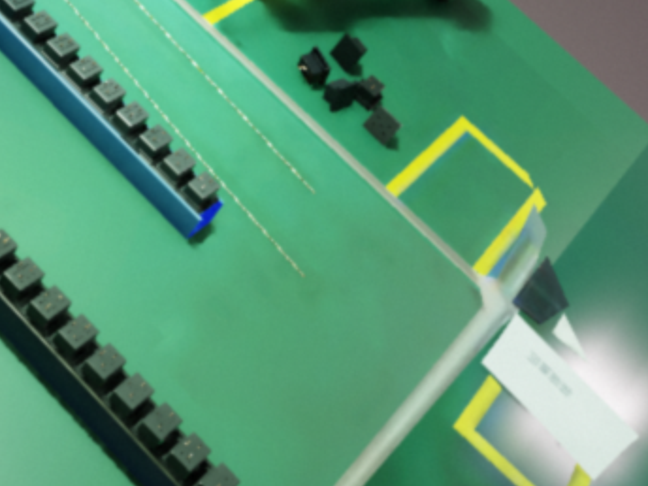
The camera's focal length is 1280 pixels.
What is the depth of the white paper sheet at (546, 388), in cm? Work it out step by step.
Actual size: about 21.7 cm
Edges: (497, 339), (615, 457)
Apparent size = sqrt((615 - 497)^2 + (457 - 339)^2) = 167 px
Distance from the camera = focal length * actual size / apparent size = 1280 * 21.7 / 167 = 166.3 cm
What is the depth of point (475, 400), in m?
1.659
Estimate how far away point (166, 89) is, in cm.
176.2
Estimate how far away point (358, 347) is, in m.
1.621
